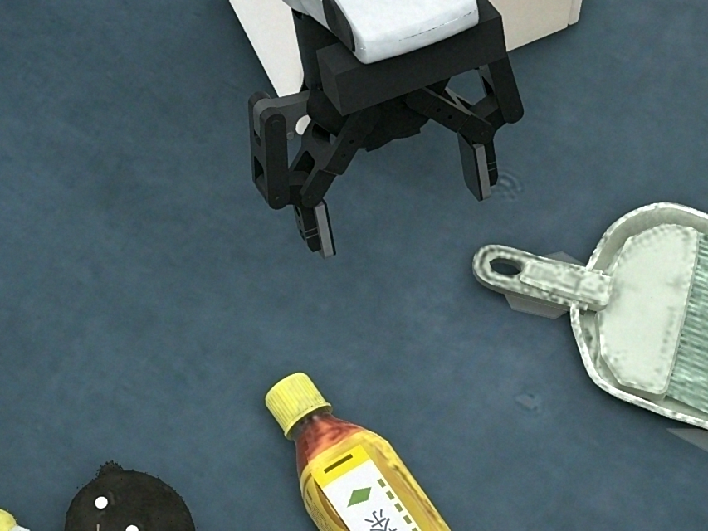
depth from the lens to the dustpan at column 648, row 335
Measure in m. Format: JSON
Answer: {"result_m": 1.89}
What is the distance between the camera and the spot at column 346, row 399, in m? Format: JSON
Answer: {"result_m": 1.89}
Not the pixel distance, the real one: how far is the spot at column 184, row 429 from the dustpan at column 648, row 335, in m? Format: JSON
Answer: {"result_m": 0.29}
